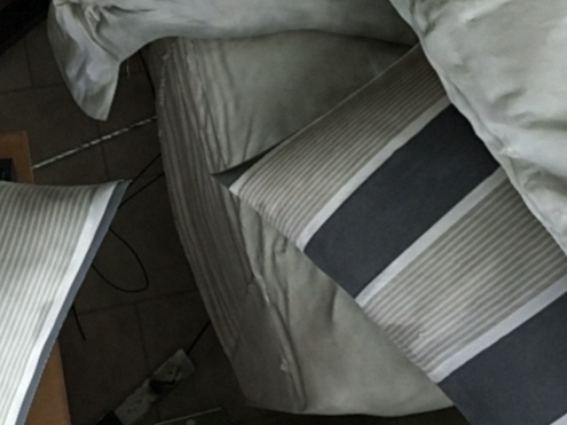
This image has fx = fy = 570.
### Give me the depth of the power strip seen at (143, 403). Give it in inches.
45.7 inches

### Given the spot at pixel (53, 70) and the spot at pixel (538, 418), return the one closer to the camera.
The spot at pixel (538, 418)

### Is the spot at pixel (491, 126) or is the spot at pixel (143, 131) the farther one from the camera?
The spot at pixel (143, 131)

